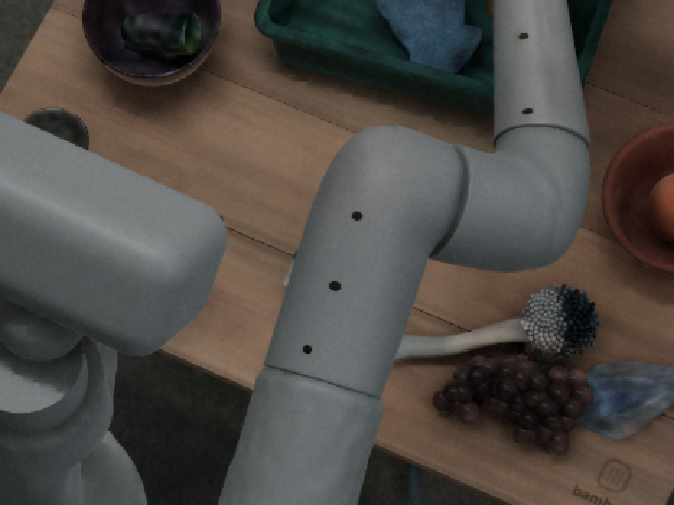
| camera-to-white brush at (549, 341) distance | 3.6 meters |
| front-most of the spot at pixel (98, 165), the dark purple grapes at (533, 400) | The spot at pixel (98, 165) |
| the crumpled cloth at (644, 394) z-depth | 3.6 meters |
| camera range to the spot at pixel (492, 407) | 3.6 meters |
